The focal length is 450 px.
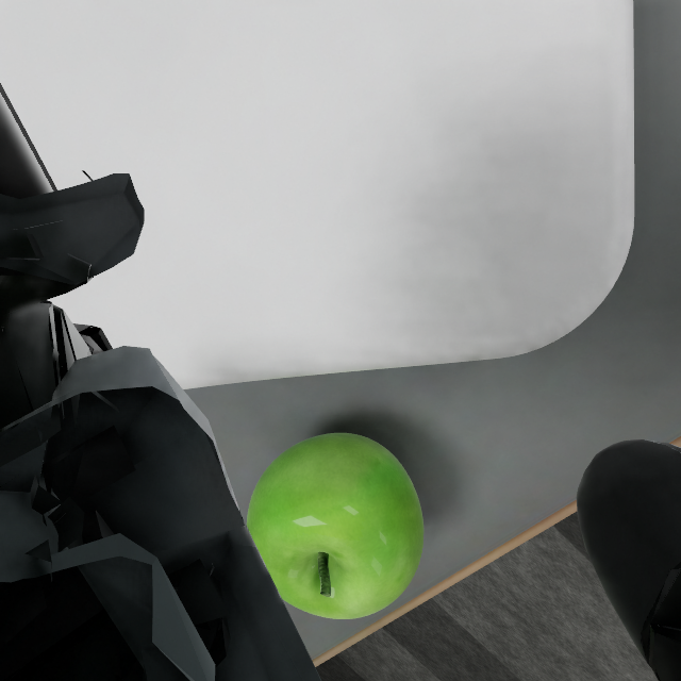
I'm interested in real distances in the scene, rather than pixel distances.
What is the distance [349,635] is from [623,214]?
303mm

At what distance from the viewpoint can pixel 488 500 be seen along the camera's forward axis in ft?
0.785

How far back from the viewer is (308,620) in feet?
0.990

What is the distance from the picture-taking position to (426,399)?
0.747ft

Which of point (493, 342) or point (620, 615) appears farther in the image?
point (493, 342)

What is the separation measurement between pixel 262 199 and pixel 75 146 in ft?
0.179

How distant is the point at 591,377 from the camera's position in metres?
0.205

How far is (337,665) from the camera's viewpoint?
58.29 inches

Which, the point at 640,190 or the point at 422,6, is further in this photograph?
the point at 640,190

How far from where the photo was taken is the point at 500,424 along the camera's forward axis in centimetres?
22.3

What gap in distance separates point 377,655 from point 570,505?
4.915 ft

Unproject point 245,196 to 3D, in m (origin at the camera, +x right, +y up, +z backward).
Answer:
(-0.024, 0.037, -0.116)

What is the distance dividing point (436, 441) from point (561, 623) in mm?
1332

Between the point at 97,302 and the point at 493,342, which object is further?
the point at 97,302

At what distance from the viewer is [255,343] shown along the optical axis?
0.425 feet

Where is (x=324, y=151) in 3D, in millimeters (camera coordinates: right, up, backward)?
(-4, 45, -108)

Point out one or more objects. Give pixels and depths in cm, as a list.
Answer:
- green apple (342, 519): 17.9 cm

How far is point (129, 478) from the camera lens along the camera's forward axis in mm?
21
